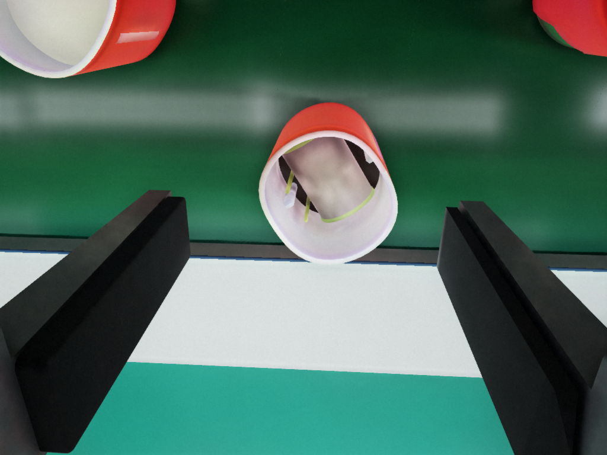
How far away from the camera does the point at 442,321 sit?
0.140 meters

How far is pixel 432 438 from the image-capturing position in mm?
164

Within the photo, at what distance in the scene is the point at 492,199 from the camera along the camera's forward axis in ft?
0.436

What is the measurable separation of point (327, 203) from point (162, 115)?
0.053 m

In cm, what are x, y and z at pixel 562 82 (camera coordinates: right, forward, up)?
(6.7, 11.9, 3.7)

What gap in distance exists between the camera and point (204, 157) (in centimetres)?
13.3

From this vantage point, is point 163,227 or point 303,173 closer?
point 163,227

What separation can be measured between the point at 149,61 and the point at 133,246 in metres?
0.077

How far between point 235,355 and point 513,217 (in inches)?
3.80

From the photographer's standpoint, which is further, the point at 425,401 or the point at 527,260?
the point at 425,401

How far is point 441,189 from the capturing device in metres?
0.133

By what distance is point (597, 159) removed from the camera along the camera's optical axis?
0.127 m

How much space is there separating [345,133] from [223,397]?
11.1 cm

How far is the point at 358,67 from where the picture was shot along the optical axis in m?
0.120

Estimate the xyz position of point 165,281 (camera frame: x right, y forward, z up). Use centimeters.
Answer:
(-2.2, 7.5, -0.9)

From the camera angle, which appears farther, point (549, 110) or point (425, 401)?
point (425, 401)

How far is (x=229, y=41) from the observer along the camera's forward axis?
0.120m
